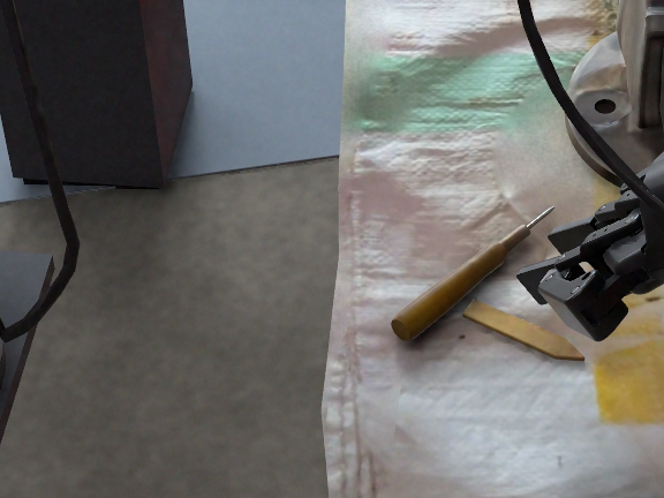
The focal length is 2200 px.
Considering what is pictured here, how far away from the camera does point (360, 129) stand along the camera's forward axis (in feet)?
4.41

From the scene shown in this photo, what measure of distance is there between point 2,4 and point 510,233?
45.5 centimetres

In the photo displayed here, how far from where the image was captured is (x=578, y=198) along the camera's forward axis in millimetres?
1295

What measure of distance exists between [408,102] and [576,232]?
0.23 meters

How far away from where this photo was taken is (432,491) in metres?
1.14

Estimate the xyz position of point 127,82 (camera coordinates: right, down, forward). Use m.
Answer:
(-0.163, -0.133, 1.755)

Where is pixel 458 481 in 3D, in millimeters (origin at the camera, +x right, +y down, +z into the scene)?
(66, 121, 1149)

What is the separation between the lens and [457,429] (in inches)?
46.33

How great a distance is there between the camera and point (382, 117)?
1.35 meters

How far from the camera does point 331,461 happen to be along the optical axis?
116.1cm

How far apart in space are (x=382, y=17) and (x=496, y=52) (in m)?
0.08

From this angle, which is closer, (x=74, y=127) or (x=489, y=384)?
(x=489, y=384)

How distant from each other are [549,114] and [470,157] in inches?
2.40

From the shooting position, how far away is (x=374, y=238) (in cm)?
127.8

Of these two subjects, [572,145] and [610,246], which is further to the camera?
[572,145]

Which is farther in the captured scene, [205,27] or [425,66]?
[205,27]

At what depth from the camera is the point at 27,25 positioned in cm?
172.6

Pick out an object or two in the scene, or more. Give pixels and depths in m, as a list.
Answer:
- yellow handled screwdriver (462, 285): 1.232 m
